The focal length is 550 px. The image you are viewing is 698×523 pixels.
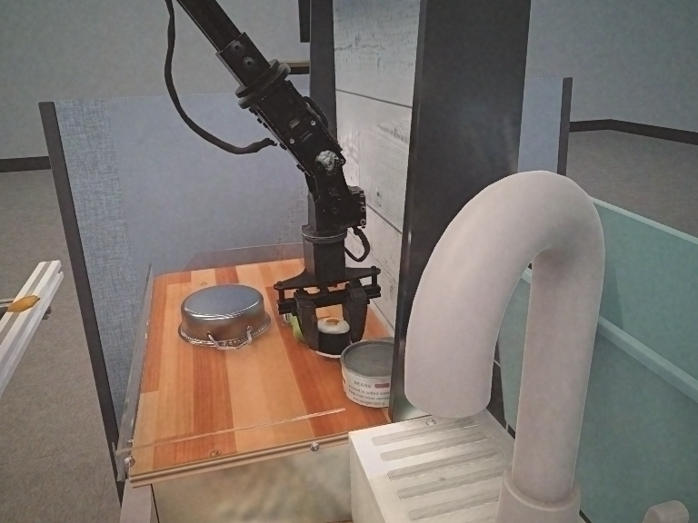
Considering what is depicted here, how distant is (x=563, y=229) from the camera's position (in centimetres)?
17.5

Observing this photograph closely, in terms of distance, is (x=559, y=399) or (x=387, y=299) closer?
(x=559, y=399)

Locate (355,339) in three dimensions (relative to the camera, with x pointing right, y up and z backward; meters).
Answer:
(0.006, -0.073, -0.518)

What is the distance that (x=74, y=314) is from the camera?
6.029 ft

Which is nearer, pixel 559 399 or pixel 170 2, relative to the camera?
pixel 559 399

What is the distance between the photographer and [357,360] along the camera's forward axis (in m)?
0.473

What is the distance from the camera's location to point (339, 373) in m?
0.503

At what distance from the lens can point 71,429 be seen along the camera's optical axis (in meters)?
1.269

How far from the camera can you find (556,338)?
0.707 ft

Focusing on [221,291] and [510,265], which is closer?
[510,265]

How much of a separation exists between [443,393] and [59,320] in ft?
6.284

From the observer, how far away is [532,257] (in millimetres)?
164

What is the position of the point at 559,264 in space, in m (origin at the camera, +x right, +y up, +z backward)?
(0.077, -0.001, -0.201)

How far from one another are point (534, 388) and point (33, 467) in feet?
4.086

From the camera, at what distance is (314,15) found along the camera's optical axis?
631mm

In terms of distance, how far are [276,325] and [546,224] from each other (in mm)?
458

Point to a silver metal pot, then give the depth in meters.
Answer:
[206,311], 0.559 meters

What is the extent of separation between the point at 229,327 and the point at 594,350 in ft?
1.278

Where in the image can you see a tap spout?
(540, 235)
